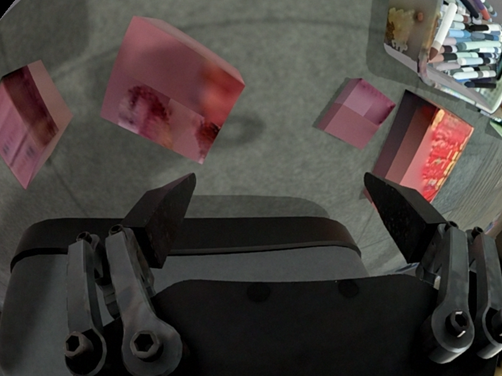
- the red box at (426, 139) sideways correction: Right 20.6 cm.
- lateral correction for the pink box at (346, 117): Right 8.1 cm.
- the spot at pixel (459, 125) L/R of the gripper: Right.
- lateral move to align with the spot at pixel (409, 156): Right 19.1 cm.
- the red box at (426, 139) approach depth from fingertips: 12.3 cm.
